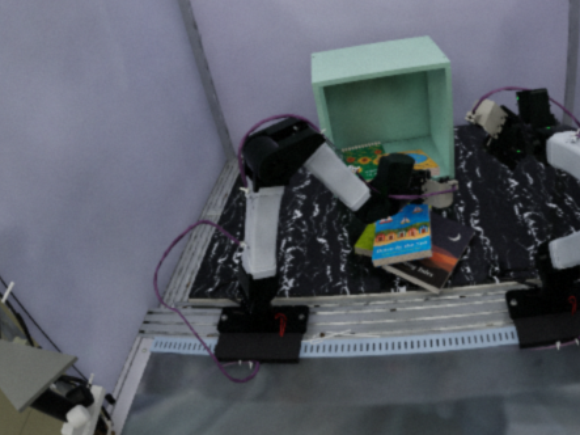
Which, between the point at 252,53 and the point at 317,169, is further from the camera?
the point at 252,53

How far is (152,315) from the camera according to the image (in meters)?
1.058

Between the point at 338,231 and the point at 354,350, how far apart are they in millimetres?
370

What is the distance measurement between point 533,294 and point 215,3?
1214mm

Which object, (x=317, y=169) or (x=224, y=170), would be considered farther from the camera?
(x=224, y=170)

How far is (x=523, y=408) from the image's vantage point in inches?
26.11

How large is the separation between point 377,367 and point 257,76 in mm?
1020

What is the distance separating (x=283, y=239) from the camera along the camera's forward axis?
1176 mm

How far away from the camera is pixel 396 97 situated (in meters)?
1.309

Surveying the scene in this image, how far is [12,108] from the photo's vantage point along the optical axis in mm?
675

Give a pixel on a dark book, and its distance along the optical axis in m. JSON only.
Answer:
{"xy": [458, 236], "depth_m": 0.998}

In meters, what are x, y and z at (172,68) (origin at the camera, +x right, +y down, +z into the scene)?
(-0.355, -0.433, 1.250)

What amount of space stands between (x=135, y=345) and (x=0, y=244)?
17.41 inches

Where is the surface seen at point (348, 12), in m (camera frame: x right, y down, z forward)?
(0.172, -0.620, 1.255)

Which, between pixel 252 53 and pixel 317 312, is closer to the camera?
pixel 317 312

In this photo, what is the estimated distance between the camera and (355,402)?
76.9 centimetres

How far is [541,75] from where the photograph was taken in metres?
1.258

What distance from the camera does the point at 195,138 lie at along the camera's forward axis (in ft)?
4.578
